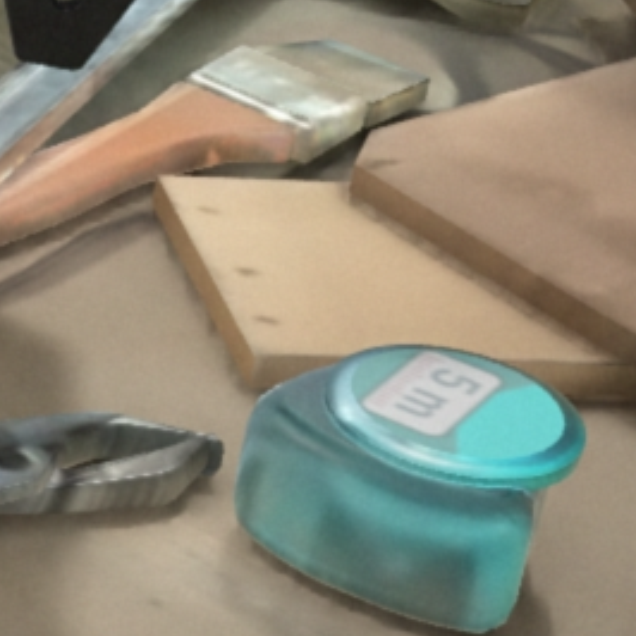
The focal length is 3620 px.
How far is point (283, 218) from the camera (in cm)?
88.1
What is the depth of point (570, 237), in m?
0.876
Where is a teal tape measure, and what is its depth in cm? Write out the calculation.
Position in the image: (345, 450)
Opposite edges: (258, 400), (537, 530)
Size in pixels = √((537 − 258)² + (530 − 400)²) = 308 px
True size ≈ 6.4 cm
Depth = focal length × true size ÷ size in pixels = 3620 × 6.4 ÷ 308 = 75.2 cm
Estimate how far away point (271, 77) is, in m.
0.945
